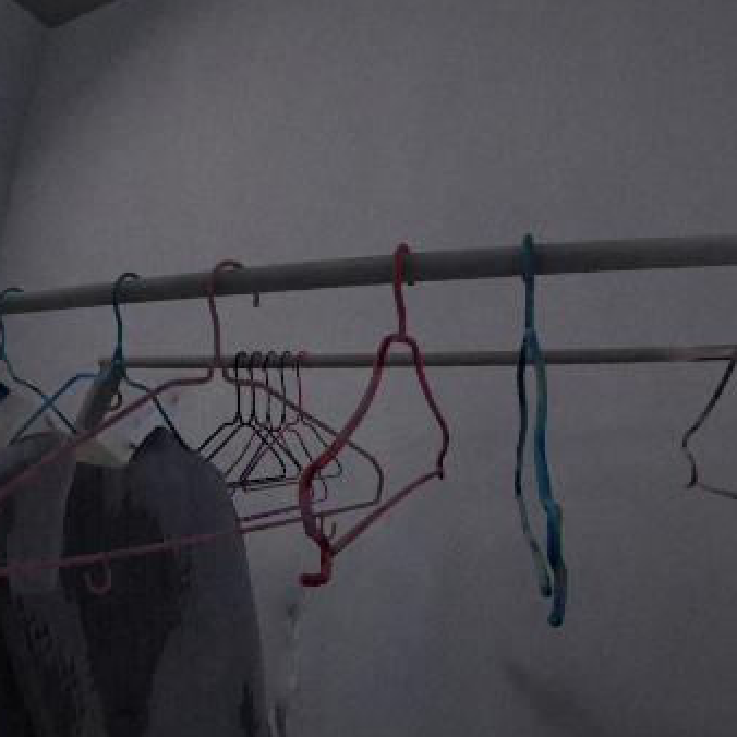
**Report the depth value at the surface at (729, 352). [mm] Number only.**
797

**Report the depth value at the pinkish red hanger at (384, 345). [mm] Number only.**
419

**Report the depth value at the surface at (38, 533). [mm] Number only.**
411

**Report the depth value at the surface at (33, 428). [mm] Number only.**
748

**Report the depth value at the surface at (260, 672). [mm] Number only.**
642

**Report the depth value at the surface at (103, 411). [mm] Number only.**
1167

